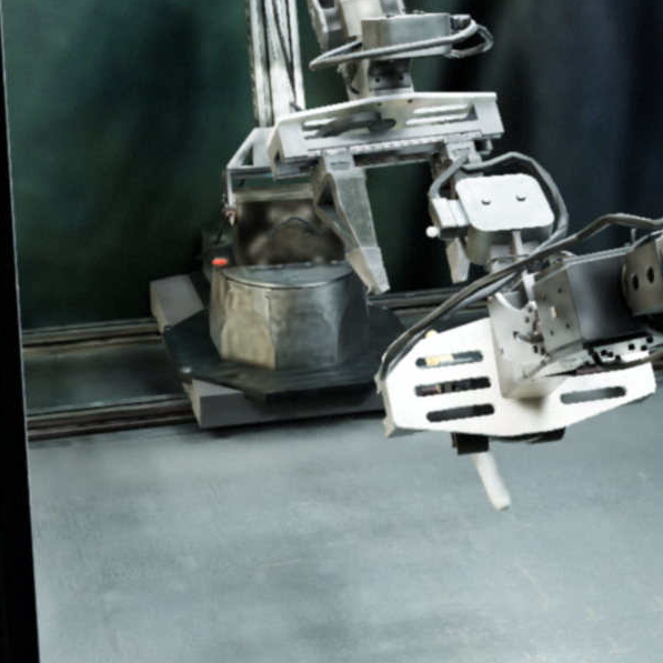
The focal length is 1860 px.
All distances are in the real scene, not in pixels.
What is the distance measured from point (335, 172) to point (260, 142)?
356 millimetres

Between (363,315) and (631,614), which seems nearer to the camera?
(631,614)

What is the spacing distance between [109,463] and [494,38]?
0.529m

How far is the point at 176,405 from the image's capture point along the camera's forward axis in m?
1.513

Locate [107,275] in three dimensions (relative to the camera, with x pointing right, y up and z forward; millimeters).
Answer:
(-202, 50, 1676)

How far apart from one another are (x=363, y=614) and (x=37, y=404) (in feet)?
1.411

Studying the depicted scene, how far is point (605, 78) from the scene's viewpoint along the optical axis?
67.07 inches

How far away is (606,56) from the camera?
1.695 m

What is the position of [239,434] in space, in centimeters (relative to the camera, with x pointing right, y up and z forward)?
(-7.4, -8.3, 150.1)

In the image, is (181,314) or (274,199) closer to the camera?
(274,199)

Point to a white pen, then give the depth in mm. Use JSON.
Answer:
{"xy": [494, 490], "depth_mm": 1078}

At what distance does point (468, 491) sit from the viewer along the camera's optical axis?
1411mm

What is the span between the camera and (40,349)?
1.648 m

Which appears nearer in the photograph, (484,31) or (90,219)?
(484,31)

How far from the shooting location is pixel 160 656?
1199mm

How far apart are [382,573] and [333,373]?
24.9 centimetres

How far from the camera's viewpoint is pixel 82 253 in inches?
65.16

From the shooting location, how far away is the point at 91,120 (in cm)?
161.0
